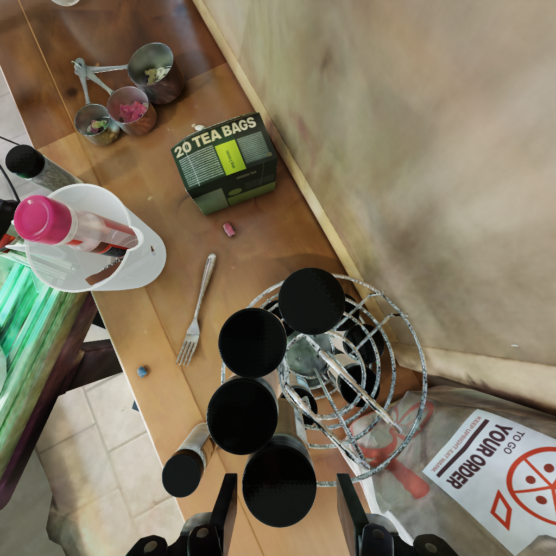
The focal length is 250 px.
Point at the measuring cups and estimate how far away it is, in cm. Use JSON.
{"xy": [157, 55], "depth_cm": 44.0}
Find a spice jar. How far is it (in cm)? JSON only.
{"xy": [313, 296], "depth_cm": 16.4}
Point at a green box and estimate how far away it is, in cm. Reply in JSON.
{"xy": [226, 166], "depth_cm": 34.4}
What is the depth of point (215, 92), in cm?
45.7
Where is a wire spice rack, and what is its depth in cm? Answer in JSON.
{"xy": [313, 365], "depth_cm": 37.1}
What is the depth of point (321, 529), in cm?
34.9
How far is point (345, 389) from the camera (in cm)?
27.5
